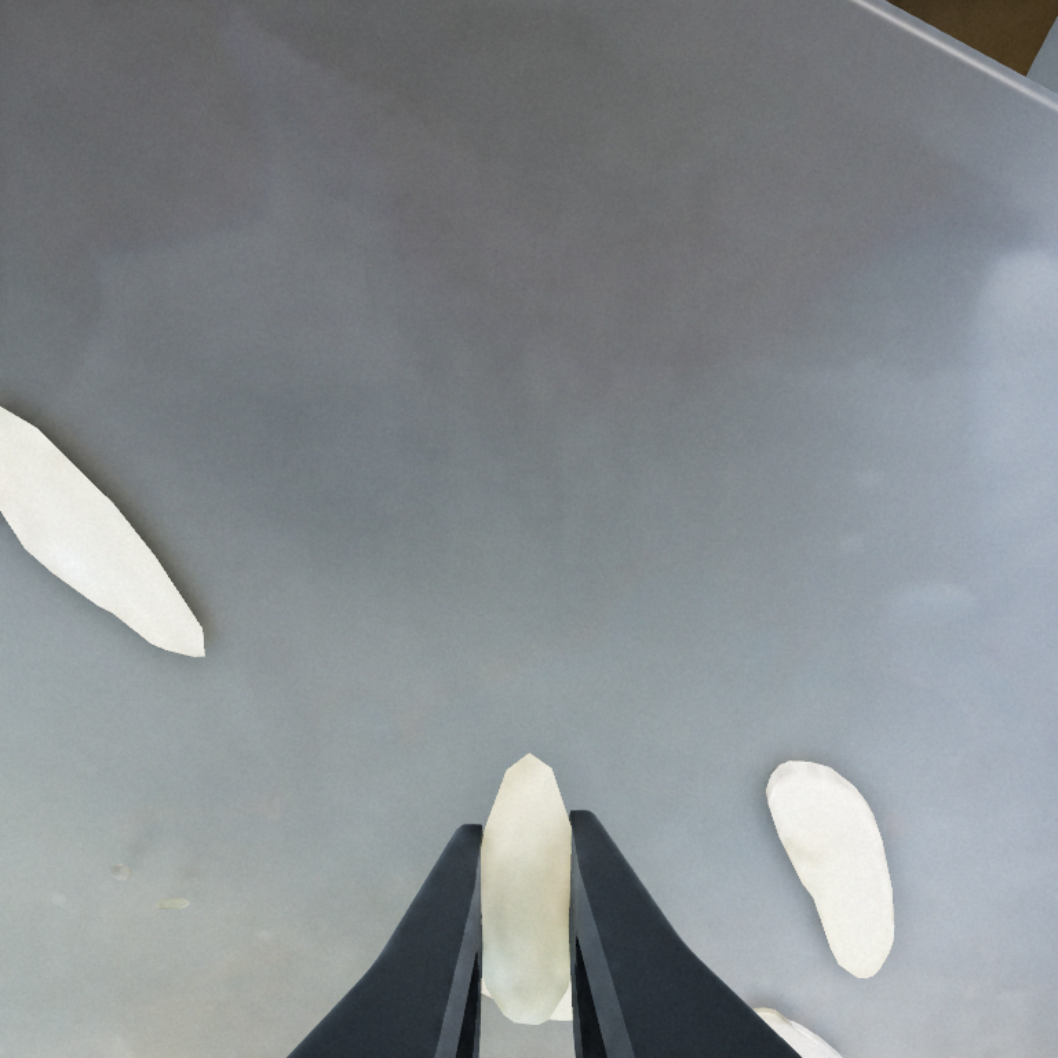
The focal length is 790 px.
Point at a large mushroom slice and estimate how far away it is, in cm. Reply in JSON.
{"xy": [853, 920], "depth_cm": 18.9}
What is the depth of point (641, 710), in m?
0.169
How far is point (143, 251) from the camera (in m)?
0.132
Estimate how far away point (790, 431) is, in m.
0.146
